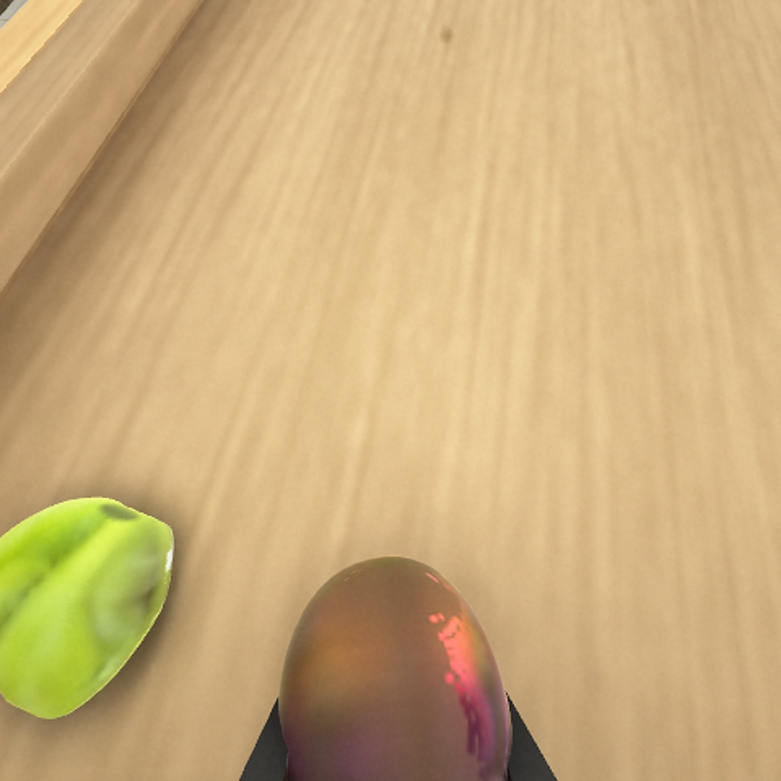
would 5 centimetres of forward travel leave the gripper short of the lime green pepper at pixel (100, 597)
no
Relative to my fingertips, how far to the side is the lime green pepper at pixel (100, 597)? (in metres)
Looks like 0.067 metres left.
